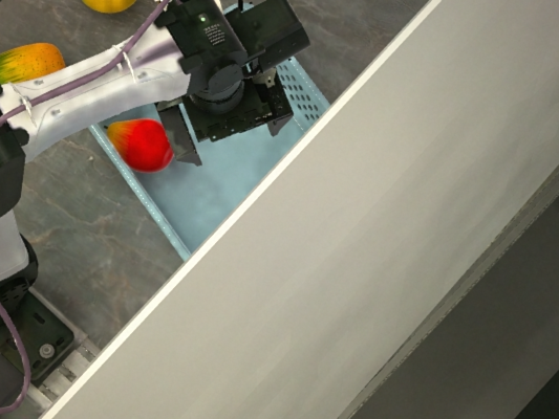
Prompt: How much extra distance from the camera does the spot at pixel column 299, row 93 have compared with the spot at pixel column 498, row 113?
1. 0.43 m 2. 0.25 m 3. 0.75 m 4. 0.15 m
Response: 1.

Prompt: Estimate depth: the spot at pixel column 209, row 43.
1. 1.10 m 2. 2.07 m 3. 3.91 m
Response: 2.

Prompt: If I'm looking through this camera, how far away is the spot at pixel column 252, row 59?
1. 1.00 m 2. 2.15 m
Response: 2.

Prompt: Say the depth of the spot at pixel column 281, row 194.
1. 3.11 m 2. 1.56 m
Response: 2.

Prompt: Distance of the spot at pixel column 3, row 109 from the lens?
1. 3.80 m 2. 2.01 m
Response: 2.

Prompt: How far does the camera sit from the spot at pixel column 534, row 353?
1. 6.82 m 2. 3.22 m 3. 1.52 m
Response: 2.

